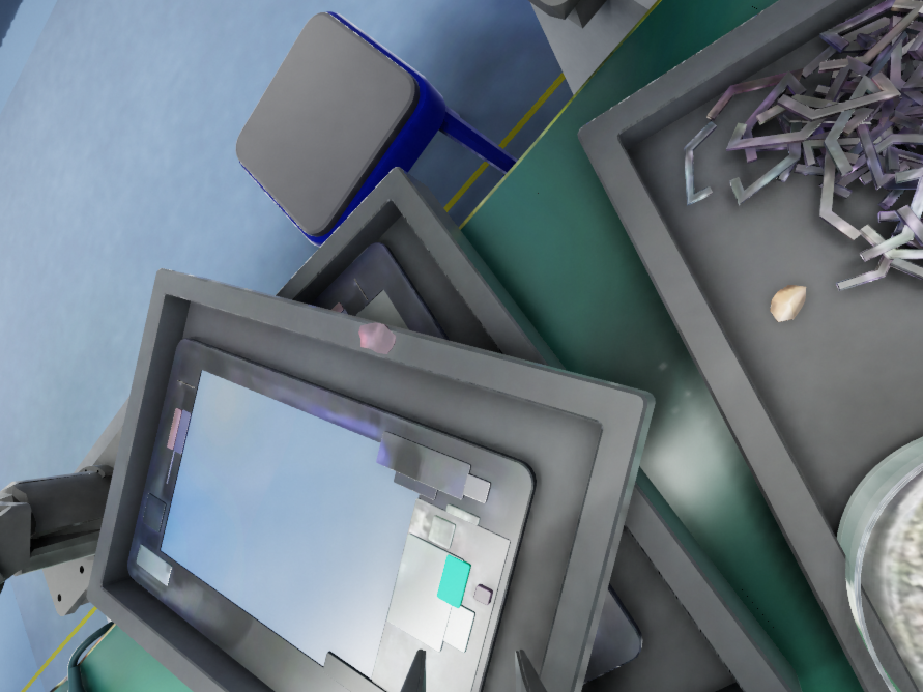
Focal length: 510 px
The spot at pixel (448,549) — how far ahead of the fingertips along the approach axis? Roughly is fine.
5 cm
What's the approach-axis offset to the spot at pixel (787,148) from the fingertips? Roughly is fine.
3 cm
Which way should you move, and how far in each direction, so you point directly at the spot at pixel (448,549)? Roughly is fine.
left by 1 cm, then up by 2 cm
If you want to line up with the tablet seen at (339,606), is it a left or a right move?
left
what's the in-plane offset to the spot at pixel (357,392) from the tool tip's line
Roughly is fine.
left by 5 cm, then up by 9 cm
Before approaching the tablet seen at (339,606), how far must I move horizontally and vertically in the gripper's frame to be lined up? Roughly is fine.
left by 6 cm, then down by 2 cm
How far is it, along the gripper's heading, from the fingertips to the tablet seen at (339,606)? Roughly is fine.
8 cm
